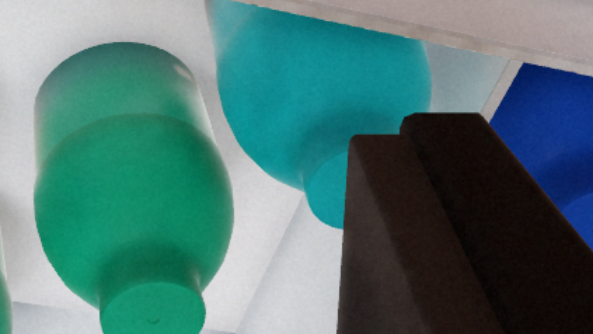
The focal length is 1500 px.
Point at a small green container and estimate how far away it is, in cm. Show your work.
Location: (131, 197)
Edges: (33, 199), (233, 199)
Size in the image = 233 - 33 = 200 px
Physical size ≈ 2.5 cm
Depth = focal length × physical size / size in the image = 1500 × 2.5 / 200 = 18.8 cm
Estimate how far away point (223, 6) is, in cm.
18.8
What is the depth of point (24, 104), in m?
0.208
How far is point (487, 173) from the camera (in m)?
0.074
